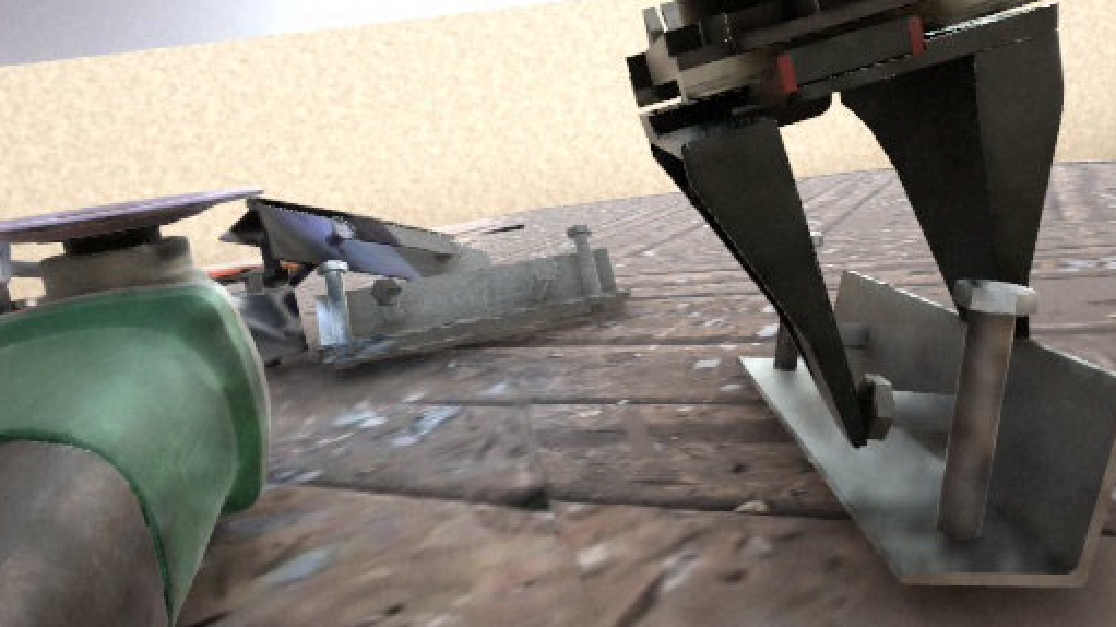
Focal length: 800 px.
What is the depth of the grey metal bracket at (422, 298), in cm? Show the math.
Physical size ~ 16.5 cm
Edge pixels: (319, 318), (611, 262)
Size in the image = sqrt((611 - 319)**2 + (318 - 262)**2) = 297 px
Depth = focal length * physical size / size in the image = 800 * 16.5 / 297 = 44.4 cm
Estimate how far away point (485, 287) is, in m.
0.46
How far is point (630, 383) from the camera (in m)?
0.33
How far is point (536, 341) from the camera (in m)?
0.42
